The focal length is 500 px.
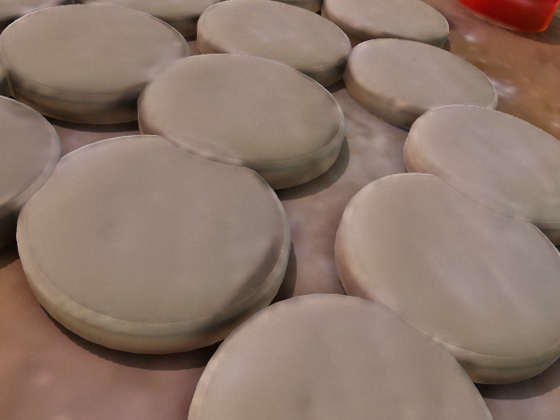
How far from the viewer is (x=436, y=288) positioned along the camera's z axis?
0.135 m

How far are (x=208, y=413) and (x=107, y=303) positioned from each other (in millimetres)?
35

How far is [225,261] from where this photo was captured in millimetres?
131

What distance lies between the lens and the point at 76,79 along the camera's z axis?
178 millimetres

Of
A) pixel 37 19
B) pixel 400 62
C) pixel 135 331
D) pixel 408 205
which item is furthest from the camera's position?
pixel 400 62

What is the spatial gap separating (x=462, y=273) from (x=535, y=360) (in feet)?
0.094

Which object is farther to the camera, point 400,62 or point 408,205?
point 400,62

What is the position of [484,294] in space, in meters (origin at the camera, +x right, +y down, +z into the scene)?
(0.056, 0.023, 0.136)

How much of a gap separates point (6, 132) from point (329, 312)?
0.356 ft

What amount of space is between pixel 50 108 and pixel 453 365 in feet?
0.494

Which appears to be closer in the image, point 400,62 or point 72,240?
point 72,240

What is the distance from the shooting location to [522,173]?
181 millimetres

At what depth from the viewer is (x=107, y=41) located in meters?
0.200

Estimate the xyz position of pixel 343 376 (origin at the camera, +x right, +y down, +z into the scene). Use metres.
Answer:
(0.014, 0.037, 0.112)

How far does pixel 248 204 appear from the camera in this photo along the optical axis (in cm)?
14.8

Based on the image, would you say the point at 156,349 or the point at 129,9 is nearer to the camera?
the point at 156,349

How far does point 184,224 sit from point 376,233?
0.181 ft

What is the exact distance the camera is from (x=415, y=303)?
130mm

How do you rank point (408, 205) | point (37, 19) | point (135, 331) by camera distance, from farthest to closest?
point (37, 19) > point (408, 205) > point (135, 331)

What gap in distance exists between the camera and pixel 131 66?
19.0 centimetres

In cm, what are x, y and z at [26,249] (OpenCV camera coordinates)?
(-6.1, 1.0, 12.5)

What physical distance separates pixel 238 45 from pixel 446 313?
14.6 centimetres

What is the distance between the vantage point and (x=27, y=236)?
0.128 metres
